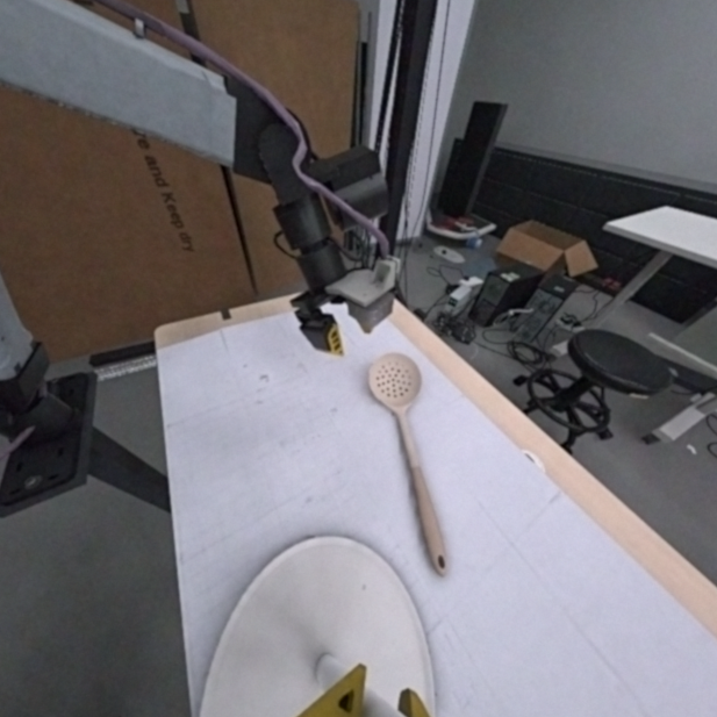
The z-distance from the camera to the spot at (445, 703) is twenty-five centimetres.
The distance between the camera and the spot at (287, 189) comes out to twenty-three centimetres.
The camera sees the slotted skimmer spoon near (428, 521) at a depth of thirty-four centimetres.
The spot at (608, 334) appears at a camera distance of ninety-eight centimetres.
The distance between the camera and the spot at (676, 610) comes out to thirty-two centimetres.
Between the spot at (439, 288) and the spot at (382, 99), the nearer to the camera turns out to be the spot at (382, 99).
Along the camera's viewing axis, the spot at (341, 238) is one hundred ninety-nine centimetres out.
